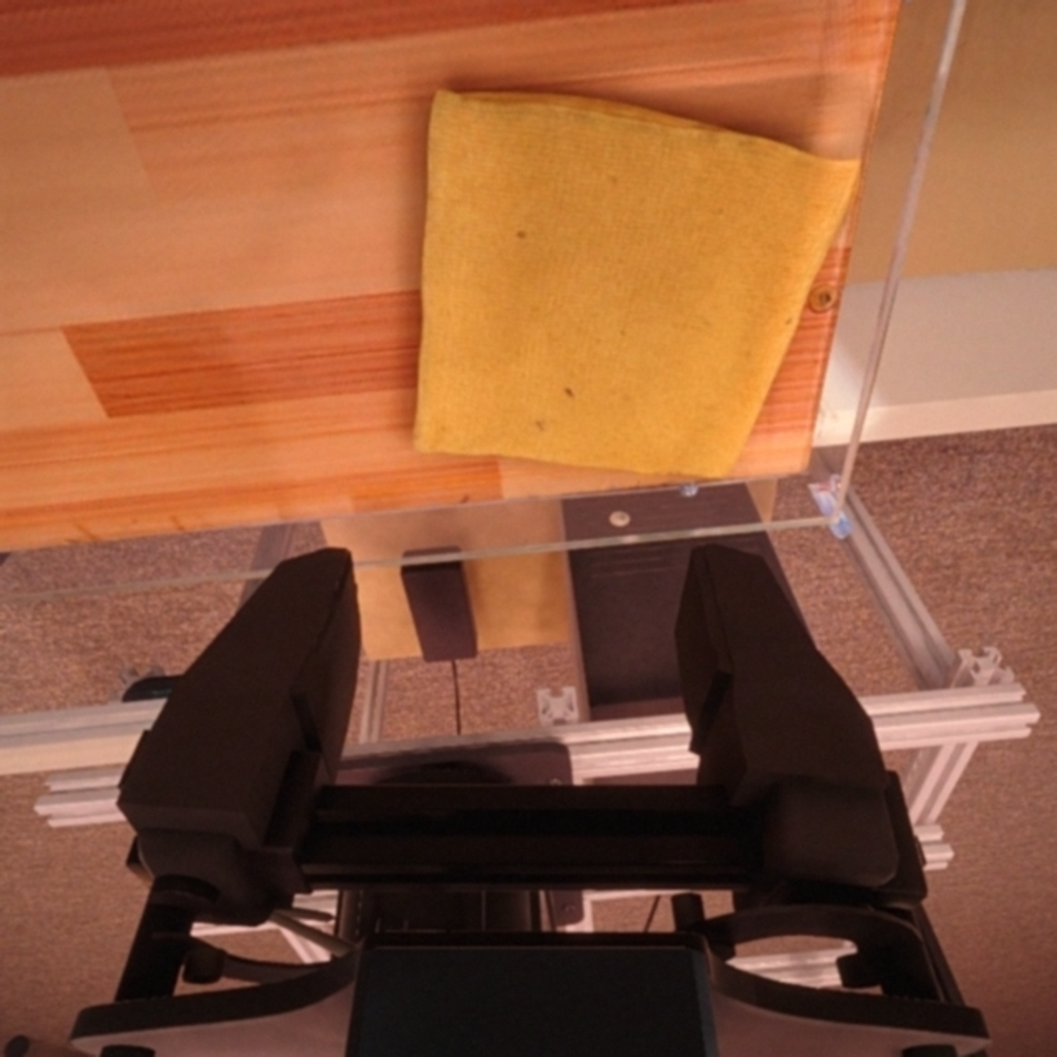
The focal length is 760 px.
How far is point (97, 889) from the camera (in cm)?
155.1
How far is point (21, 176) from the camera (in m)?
0.183
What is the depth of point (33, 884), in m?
1.521
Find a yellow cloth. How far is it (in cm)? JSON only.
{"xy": [599, 314], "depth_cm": 20.4}
